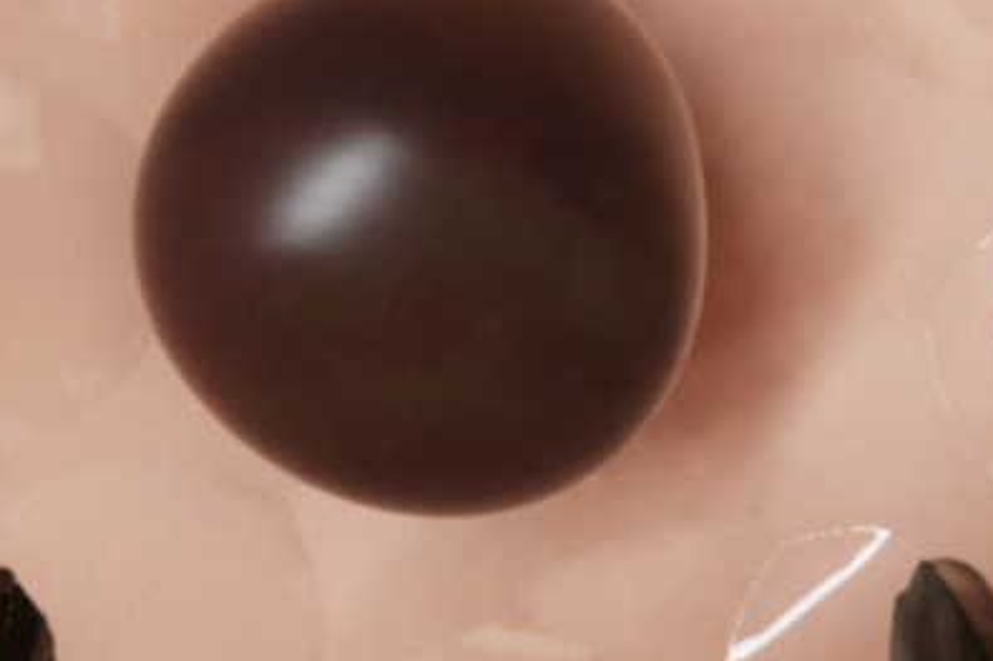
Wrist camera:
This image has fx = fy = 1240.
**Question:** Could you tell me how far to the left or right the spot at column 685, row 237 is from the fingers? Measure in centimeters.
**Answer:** 2.0 centimeters to the right.

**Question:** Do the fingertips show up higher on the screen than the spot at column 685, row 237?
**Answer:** No.

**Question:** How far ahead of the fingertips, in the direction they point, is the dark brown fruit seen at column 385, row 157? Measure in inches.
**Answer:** 0.9 inches.

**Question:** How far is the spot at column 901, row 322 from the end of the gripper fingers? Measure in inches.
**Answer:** 3.3 inches.

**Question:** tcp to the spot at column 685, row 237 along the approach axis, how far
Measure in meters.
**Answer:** 0.028 meters.

